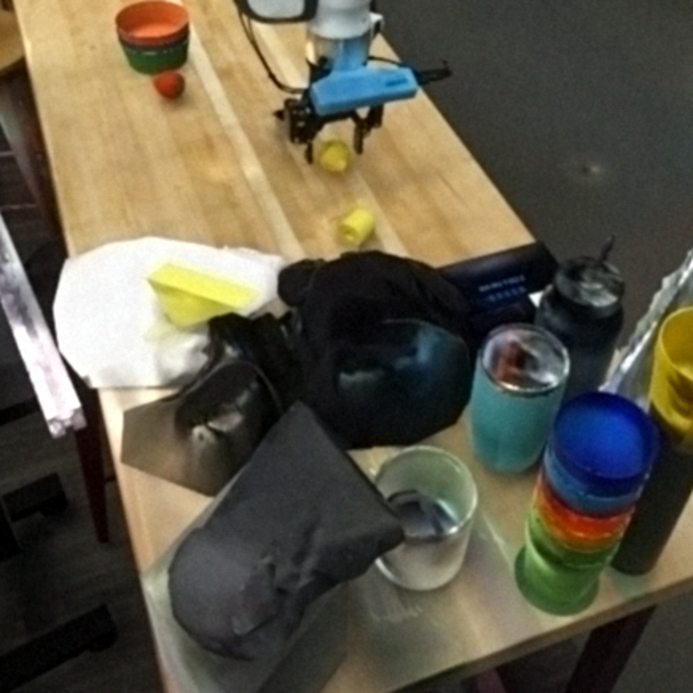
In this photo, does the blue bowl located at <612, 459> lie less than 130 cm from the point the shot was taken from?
Yes
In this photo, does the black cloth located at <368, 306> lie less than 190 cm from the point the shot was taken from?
Yes
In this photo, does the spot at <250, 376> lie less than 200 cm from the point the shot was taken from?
Yes
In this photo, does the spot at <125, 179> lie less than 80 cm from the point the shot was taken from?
No
